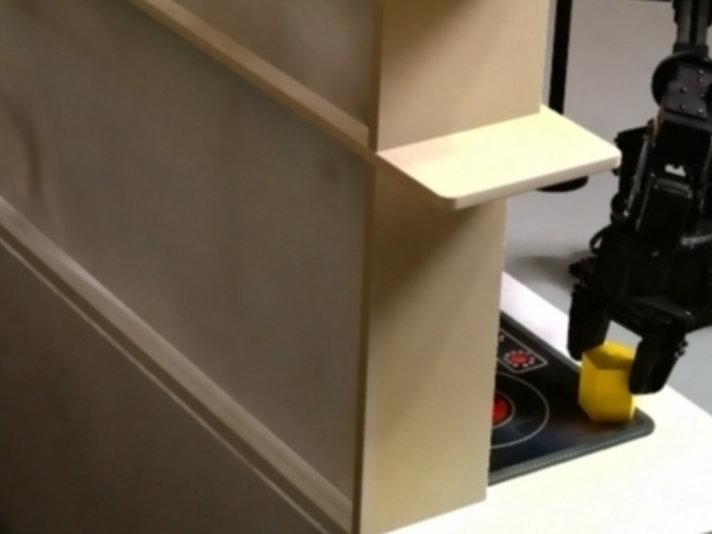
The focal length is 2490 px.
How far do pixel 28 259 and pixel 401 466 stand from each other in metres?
0.463

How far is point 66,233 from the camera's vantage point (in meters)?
1.860

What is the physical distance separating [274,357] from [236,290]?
0.183 feet

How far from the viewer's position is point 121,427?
179.2cm

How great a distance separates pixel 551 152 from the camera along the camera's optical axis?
4.666 ft

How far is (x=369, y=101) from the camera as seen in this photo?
4.715 feet

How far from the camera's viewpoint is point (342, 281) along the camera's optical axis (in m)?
1.518

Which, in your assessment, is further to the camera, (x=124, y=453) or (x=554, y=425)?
(x=124, y=453)

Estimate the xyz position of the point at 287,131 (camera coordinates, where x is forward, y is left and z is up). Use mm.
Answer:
(1532, 42, 83)

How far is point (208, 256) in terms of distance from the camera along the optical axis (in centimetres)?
166.7

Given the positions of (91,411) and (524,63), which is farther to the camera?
(91,411)

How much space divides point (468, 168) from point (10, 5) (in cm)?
57.4

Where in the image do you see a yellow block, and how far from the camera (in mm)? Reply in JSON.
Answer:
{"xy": [599, 399], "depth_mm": 1661}

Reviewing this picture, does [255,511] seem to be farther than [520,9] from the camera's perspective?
Yes

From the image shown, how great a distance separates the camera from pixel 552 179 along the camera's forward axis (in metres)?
1.400

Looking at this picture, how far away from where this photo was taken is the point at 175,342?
1.742 meters

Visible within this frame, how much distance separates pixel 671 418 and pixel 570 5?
0.623 m

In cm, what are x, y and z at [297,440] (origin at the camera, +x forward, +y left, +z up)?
(162.0, 3.8, -11.3)
